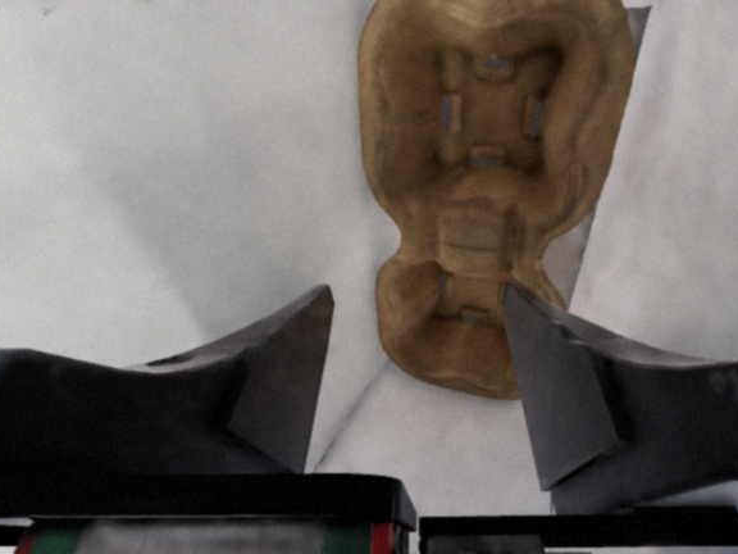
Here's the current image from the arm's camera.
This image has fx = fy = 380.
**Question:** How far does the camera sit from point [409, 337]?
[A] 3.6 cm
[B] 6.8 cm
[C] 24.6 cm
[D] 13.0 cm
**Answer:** [C]

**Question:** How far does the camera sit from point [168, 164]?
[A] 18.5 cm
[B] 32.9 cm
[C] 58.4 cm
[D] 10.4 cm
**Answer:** [D]

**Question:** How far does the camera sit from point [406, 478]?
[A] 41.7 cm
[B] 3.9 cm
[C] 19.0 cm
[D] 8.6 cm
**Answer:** [C]

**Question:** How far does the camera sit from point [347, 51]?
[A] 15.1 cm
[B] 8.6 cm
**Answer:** [A]

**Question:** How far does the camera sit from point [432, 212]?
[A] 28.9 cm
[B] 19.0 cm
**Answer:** [B]

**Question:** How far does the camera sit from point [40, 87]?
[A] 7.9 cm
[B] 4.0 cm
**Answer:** [A]

